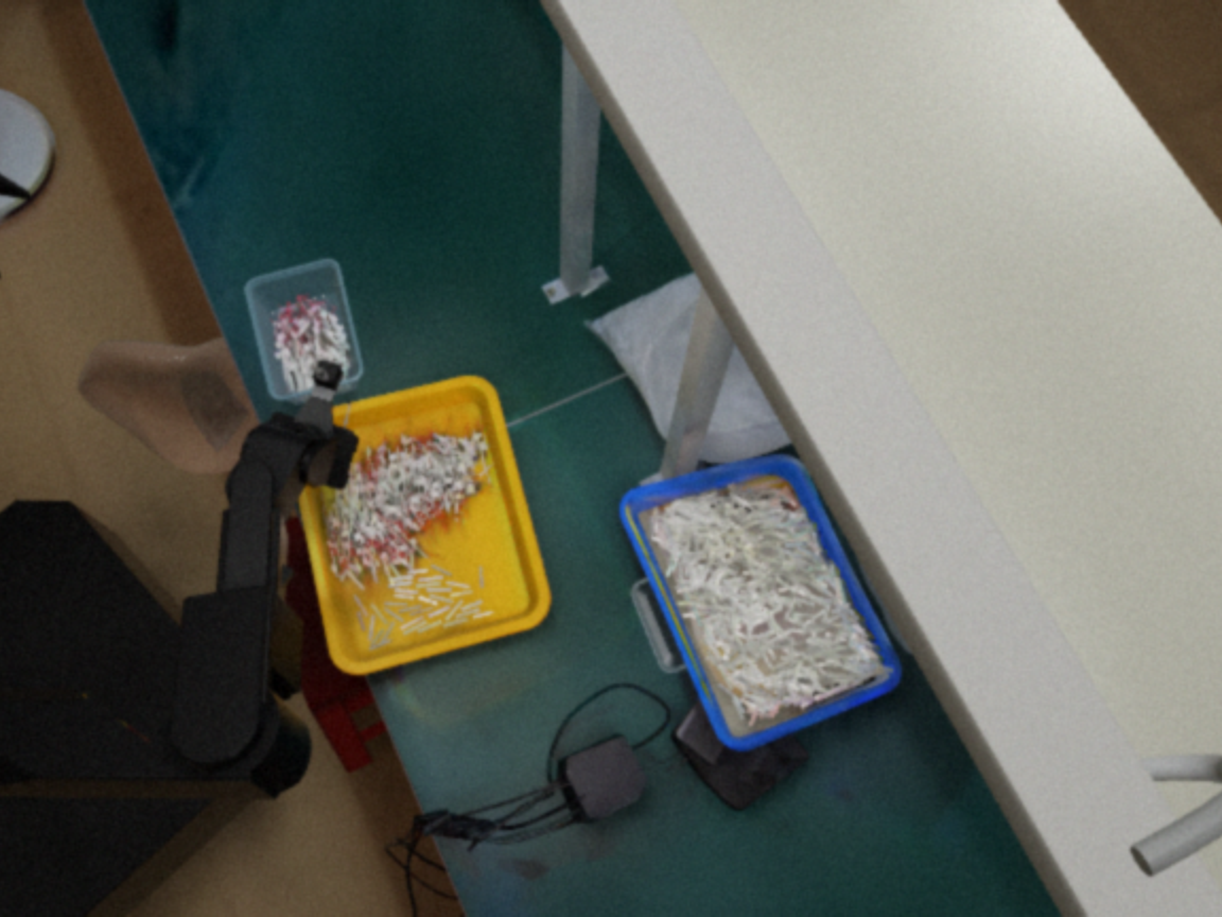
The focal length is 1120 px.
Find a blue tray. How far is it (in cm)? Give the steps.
Pixel: (643, 497)
Endpoints: (707, 469), (818, 721)
Span in pixels = √((818 - 707)² + (721 - 469)²) = 275 px
True span ≈ 32.6 cm
Distance from the camera = focal length · true span / span in pixels = 1120 · 32.6 / 275 = 132.8 cm
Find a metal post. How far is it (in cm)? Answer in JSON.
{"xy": [573, 219], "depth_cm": 131.1}
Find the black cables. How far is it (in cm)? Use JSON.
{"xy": [431, 824], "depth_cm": 120.7}
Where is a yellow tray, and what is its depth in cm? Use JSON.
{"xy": [493, 514], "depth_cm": 138.0}
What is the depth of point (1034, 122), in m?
0.919
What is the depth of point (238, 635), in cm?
101.7
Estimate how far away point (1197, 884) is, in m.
0.469
